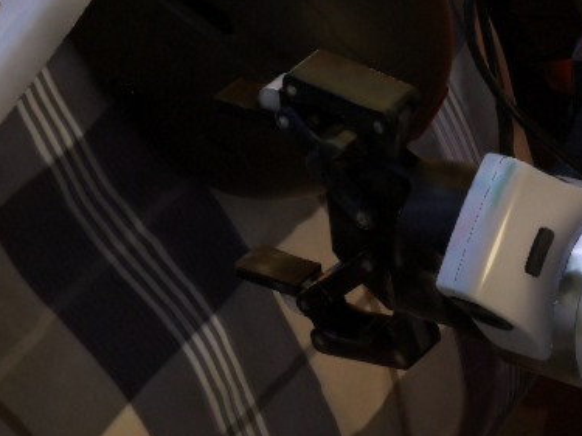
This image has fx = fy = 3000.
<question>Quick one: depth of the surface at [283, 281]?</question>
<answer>Maybe 1.43 m.</answer>
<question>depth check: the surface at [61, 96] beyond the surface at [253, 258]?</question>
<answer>yes</answer>
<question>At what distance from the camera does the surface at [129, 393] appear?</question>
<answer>Maybe 1.90 m.</answer>
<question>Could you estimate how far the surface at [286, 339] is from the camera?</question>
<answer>Approximately 2.02 m.</answer>
